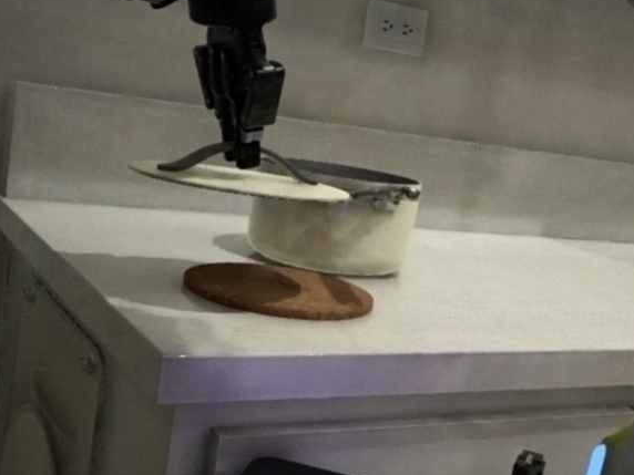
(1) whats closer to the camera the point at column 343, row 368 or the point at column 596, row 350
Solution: The point at column 343, row 368
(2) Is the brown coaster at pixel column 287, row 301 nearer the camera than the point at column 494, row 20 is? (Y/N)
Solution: Y
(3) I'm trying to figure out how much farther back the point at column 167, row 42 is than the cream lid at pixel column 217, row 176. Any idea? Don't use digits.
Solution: Four hundred ninety-two millimetres
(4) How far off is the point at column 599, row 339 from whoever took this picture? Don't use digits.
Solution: Eight hundred seventy-nine millimetres
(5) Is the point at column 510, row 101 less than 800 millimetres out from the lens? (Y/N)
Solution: N
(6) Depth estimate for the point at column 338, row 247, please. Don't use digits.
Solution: Nine hundred seventy-five millimetres
